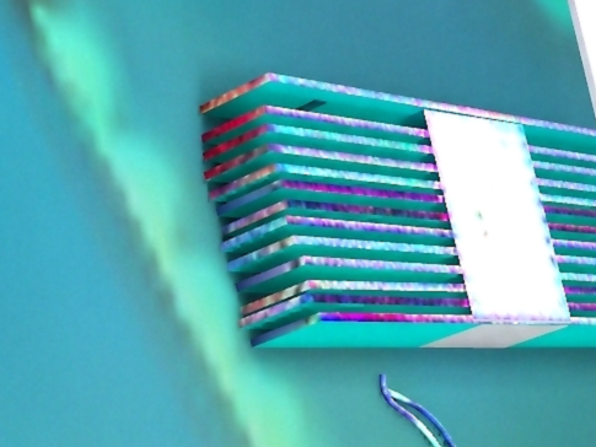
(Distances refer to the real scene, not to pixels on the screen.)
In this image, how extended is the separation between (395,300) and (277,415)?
0.04 m

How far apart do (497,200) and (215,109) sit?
9.1cm

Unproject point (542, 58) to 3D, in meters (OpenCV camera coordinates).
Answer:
(0.078, -0.053, 0.659)

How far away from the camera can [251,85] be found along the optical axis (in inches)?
20.10

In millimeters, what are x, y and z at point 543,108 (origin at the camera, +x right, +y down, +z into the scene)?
(77, -36, 650)

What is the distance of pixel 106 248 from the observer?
18.94 inches

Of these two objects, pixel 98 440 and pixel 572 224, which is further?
pixel 572 224

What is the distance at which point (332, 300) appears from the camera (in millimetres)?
500

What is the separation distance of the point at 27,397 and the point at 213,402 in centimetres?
5.8

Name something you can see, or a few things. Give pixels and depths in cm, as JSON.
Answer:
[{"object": "thin curved band", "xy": [390, 400], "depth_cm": 54.0}]

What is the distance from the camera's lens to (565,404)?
605mm

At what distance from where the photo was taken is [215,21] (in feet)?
1.77

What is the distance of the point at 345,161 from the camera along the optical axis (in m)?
0.52

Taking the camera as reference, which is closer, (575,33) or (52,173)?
(52,173)

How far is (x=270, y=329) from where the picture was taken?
1.693ft

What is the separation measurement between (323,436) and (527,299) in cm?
7.9

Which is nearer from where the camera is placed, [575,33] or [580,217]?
[580,217]

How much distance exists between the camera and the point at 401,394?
544 mm
